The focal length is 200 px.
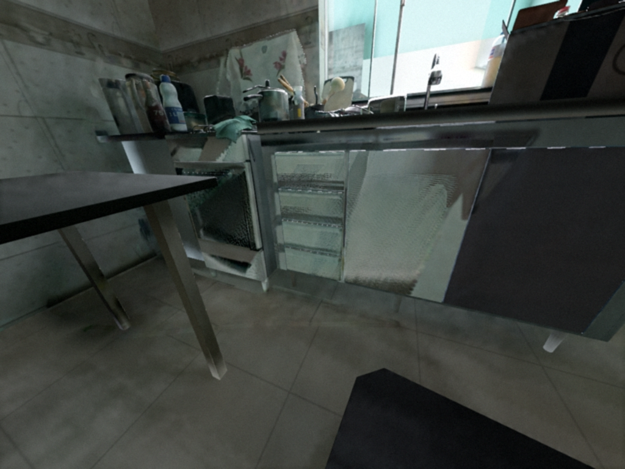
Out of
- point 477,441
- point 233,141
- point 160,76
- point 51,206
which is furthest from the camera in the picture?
point 160,76

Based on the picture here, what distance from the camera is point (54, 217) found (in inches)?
12.16

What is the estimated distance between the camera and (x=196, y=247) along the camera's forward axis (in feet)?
5.12

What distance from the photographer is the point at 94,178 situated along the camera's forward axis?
0.63 m

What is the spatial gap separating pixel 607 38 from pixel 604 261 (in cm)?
59.7

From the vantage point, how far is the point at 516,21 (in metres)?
0.63

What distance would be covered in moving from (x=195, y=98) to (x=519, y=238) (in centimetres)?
194.2

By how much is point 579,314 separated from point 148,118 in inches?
79.32

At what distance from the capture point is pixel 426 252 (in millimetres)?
797

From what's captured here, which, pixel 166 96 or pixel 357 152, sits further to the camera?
pixel 166 96

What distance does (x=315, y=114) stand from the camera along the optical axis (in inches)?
39.95

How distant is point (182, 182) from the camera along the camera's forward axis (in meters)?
0.51

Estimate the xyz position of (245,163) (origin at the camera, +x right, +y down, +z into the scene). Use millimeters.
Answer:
(-299, -318, 895)

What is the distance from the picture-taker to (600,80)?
52.5 centimetres

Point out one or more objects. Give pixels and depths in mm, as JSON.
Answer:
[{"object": "cupboard door", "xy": [393, 202], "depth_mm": 766}, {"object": "drawer", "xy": [299, 235], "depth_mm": 1000}, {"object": "green cloth", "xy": [222, 127], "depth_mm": 853}]

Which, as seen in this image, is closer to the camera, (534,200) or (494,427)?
(494,427)

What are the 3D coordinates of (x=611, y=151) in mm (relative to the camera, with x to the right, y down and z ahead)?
(766, -214, 514)

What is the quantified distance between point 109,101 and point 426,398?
1.93m
